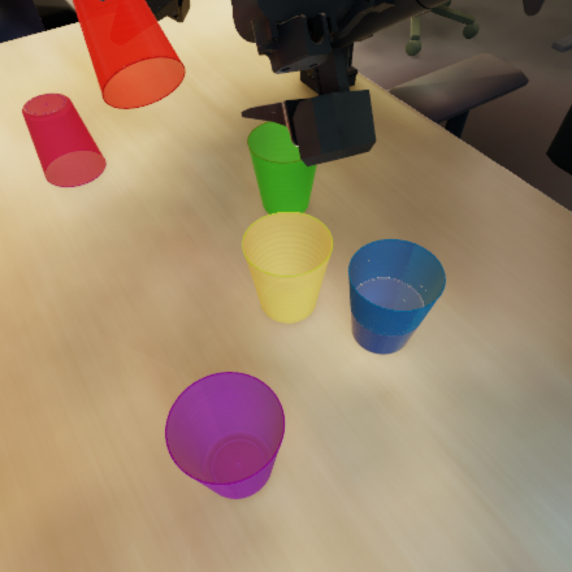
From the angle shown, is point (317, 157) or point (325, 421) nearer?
point (317, 157)

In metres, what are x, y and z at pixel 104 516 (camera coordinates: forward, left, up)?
(0.314, 0.136, -0.174)

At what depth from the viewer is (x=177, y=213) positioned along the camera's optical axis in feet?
1.744

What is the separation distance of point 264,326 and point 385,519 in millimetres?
198

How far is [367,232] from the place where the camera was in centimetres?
50.7

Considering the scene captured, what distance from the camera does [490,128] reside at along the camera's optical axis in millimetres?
1962

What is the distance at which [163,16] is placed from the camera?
46.5cm

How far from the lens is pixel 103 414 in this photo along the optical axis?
36.8 cm

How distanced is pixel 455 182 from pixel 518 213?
82 millimetres

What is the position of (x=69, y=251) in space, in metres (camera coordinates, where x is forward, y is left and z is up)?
(0.494, 0.237, 0.033)

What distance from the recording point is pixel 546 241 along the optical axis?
1.620ft

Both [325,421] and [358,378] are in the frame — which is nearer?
[325,421]

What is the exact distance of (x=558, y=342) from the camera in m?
0.408

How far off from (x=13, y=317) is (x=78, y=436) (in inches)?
6.12

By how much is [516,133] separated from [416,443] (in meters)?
1.949

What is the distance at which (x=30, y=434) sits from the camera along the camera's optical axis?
0.357 m
